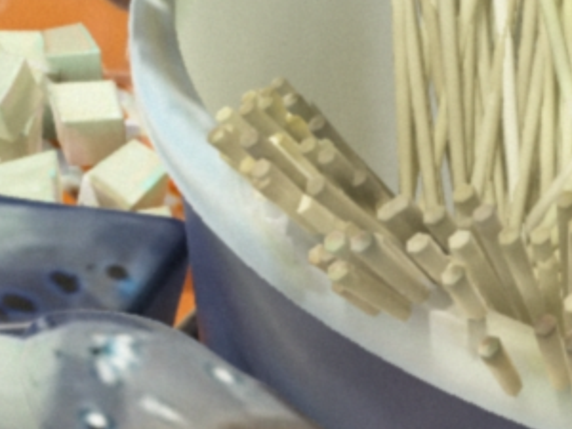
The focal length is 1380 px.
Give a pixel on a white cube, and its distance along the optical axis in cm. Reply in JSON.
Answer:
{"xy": [86, 132], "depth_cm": 48.2}

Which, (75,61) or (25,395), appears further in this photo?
(75,61)

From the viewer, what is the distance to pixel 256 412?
265mm

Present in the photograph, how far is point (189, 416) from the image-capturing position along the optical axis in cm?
26.3

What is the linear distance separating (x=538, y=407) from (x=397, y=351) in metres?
0.024

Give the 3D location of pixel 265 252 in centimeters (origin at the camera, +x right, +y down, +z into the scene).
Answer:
(-0.3, 0.6, 23.4)

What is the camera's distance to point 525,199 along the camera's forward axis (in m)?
0.341

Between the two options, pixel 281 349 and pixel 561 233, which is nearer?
pixel 561 233

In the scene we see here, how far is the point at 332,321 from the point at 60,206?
0.096m

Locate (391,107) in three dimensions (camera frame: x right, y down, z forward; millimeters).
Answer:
(30, -30, 393)

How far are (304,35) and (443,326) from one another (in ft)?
0.512

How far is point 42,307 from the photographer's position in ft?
0.942

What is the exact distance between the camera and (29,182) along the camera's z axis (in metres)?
0.426

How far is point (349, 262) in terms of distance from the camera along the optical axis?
199 millimetres

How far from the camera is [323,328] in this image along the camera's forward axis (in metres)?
0.246

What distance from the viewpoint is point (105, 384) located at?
10.49 inches

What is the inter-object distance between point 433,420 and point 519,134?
0.117 meters

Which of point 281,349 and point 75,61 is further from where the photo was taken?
point 75,61
